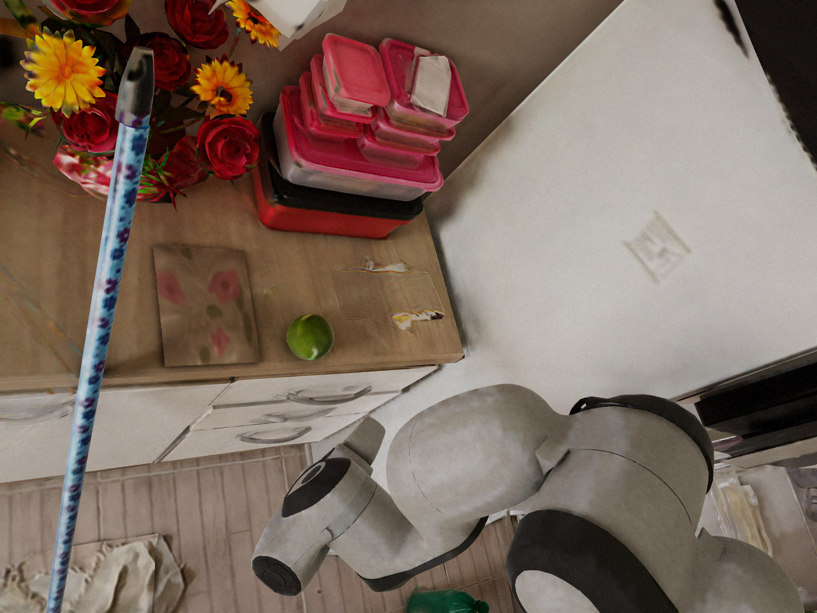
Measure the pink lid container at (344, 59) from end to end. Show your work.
True size ≈ 9.7 cm
Edge pixels: (346, 37), (362, 109)
Size in the image = sqrt((362 - 346)^2 + (109 - 37)^2) = 74 px
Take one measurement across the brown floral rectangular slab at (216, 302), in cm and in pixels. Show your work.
True size ≈ 12.9 cm
Edge pixels: (159, 308), (251, 299)
Size in the image = sqrt((251 - 159)^2 + (308 - 299)^2) = 92 px
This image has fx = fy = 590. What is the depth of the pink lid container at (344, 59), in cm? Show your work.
Depth = focal length * true size / size in the image = 590 * 9.7 / 74 = 77.3 cm
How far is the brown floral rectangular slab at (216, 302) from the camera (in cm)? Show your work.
Depth = focal length * true size / size in the image = 590 * 12.9 / 92 = 82.7 cm
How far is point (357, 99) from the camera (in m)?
0.799
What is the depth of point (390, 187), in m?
0.955
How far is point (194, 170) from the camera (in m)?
0.773
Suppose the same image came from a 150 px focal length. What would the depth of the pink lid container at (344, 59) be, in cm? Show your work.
Depth = focal length * true size / size in the image = 150 * 9.7 / 74 = 19.7 cm
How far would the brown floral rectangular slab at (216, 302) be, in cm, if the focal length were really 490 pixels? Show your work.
Depth = focal length * true size / size in the image = 490 * 12.9 / 92 = 68.7 cm
